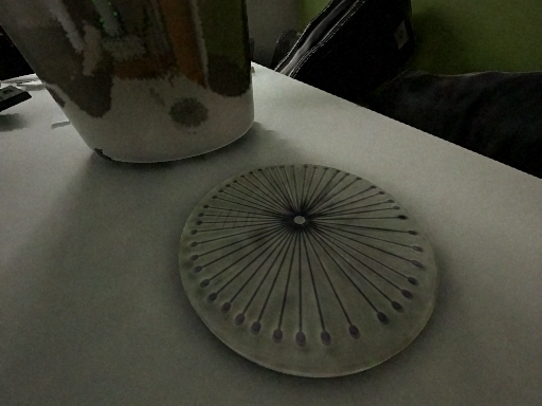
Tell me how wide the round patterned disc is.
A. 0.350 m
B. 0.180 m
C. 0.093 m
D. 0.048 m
C
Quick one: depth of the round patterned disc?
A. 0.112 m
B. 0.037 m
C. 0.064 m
C
